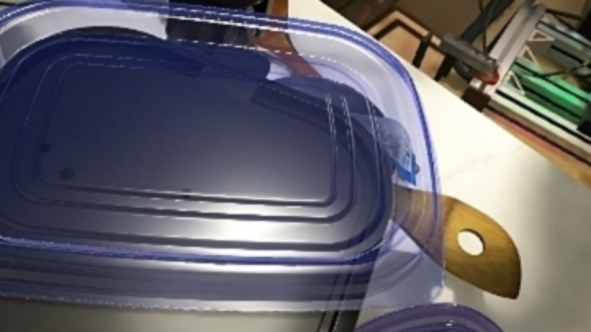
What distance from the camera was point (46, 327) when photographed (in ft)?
0.43

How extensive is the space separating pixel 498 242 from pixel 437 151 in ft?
0.50

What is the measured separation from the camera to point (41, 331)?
130mm

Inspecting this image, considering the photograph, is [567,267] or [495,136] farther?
[495,136]

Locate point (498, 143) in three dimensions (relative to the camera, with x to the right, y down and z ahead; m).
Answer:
(0.206, -0.023, 0.546)

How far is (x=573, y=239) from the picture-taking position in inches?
19.38

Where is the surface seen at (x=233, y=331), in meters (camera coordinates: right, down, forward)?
(-0.017, 0.044, 0.138)

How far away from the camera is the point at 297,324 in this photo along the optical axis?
0.14 metres

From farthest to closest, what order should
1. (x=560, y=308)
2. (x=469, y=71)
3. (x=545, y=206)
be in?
(x=469, y=71) > (x=545, y=206) > (x=560, y=308)

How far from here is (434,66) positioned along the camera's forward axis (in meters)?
1.98

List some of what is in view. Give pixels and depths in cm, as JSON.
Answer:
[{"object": "light wooden utensil", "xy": [496, 242], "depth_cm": 39.0}, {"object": "blue lid", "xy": [90, 154], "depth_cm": 15.8}]

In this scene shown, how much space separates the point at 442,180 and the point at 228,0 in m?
0.29

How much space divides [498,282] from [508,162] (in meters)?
0.20

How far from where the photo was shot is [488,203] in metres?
0.50

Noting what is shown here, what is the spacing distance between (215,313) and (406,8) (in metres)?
2.17

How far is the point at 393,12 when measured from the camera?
2.12m

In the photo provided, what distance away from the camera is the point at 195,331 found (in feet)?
0.45

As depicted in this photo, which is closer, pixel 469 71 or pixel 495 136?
pixel 495 136
